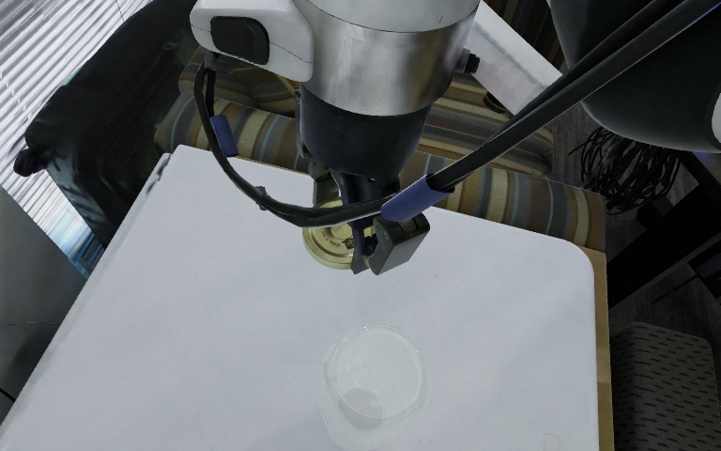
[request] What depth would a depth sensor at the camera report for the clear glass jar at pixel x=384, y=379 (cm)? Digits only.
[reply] 36.9
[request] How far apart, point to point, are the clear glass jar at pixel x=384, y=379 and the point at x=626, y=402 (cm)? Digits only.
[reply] 44.3
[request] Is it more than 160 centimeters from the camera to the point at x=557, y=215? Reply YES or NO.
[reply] NO
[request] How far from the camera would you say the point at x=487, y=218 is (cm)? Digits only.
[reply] 74.2
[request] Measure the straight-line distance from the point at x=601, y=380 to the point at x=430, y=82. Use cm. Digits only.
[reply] 53.8
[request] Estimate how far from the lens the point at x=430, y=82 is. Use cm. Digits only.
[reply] 21.8
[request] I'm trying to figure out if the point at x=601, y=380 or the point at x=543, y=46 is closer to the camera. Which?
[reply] point at x=601, y=380
